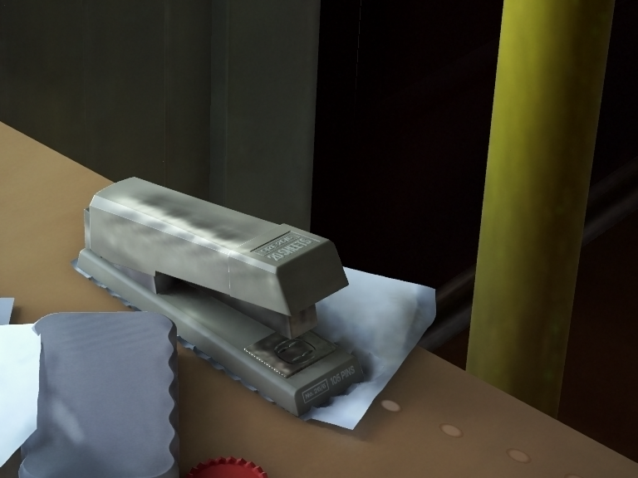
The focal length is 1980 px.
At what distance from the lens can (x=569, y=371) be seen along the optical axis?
2.03 metres

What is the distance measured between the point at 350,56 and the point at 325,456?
3.456 ft

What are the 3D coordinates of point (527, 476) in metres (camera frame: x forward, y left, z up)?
(0.756, -0.080, -0.091)

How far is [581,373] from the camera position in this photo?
2.03 meters

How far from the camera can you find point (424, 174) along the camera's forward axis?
196.8 cm

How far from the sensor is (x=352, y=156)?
1.86 metres

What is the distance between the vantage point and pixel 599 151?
224.0cm

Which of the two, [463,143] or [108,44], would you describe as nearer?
[108,44]

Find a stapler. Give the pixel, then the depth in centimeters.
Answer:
(139, 237), 82.0 centimeters

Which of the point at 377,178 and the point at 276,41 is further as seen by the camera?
the point at 377,178

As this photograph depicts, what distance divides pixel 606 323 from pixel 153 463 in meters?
1.43

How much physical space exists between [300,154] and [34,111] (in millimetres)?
324

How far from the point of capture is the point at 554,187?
116.3 cm

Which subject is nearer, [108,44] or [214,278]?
[214,278]

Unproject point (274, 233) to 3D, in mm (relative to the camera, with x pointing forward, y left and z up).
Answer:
(786, 18, 2)

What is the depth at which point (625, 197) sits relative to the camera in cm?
229.2

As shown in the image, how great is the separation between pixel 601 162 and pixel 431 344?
354mm

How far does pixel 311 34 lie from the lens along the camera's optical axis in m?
1.67
